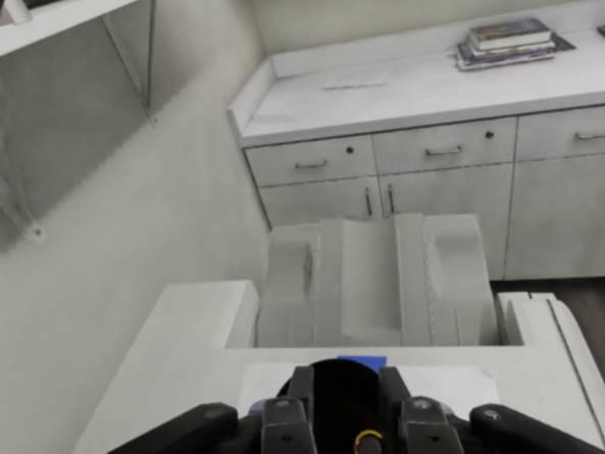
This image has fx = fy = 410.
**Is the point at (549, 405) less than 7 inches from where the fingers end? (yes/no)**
No.

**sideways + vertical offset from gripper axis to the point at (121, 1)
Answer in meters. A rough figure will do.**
left: 0.22; up: 0.30

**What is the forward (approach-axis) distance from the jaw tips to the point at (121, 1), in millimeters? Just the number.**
232

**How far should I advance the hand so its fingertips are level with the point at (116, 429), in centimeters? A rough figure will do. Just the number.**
31

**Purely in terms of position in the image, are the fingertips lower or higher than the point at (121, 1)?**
Lower.

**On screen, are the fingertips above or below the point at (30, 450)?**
Above.

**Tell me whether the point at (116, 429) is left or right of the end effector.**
left

